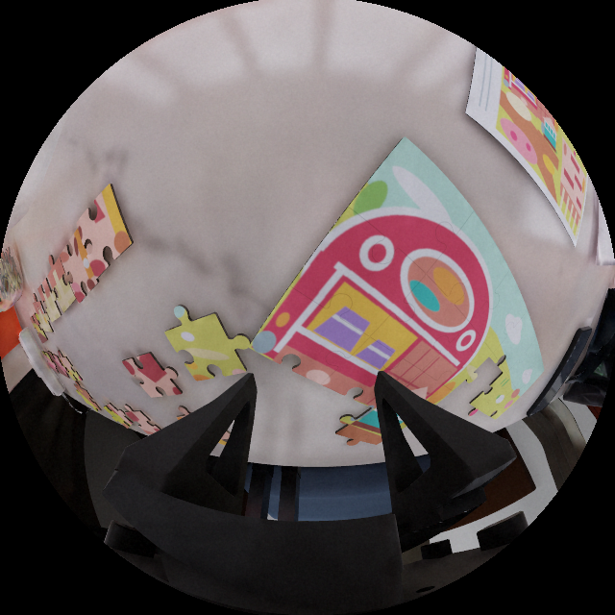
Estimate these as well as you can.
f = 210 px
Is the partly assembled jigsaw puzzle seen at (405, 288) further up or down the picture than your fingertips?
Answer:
The partly assembled jigsaw puzzle seen at (405, 288) is further up in the picture.
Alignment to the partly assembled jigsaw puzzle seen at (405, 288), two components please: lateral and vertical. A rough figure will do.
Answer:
About 2 inches right and 2 inches up.
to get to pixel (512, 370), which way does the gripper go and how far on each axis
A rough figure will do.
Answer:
Move the gripper 8 inches right, 1 inch down and 1 inch forward.
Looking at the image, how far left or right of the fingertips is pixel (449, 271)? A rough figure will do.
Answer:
Close to 3 inches right.
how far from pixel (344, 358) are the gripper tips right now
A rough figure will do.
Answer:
roughly 1 inch
